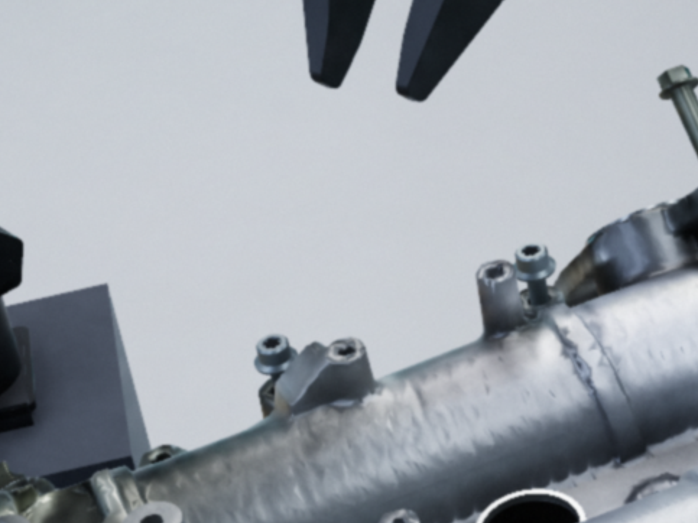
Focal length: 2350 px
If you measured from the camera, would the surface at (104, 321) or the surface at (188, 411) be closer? the surface at (104, 321)
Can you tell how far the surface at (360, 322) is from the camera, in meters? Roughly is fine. approx. 2.4 metres
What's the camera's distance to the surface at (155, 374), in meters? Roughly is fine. approx. 2.4 metres
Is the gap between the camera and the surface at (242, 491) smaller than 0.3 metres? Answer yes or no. no
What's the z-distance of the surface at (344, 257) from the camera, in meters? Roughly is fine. approx. 2.5 metres
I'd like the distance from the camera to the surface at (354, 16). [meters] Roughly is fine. approx. 0.6 metres
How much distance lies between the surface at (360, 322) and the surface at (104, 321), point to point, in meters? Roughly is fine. approx. 1.3 metres
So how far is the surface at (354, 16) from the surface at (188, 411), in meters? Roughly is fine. approx. 1.7 metres
